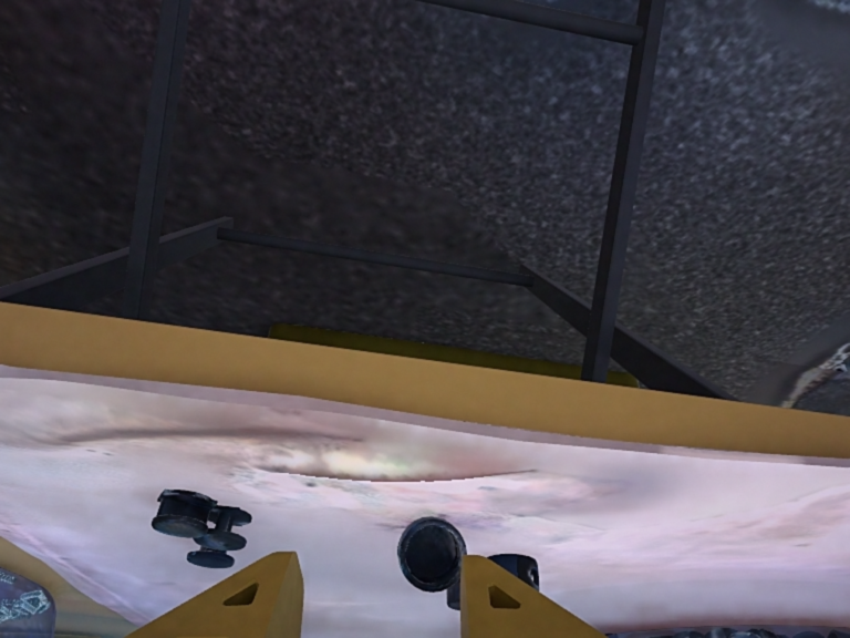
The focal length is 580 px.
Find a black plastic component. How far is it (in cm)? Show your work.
Pixel: (225, 539)
Edges: (218, 550), (228, 506)
Span in pixels = √((228 - 218)² + (550 - 506)²) = 45 px
Actual span ≈ 1.2 cm
Distance = focal length × actual span / span in pixels = 580 × 1.2 / 45 = 15.5 cm
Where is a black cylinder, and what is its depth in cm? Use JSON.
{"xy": [435, 562], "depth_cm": 14.6}
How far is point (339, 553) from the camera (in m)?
0.180
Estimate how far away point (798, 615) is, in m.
0.229
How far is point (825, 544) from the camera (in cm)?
14.8
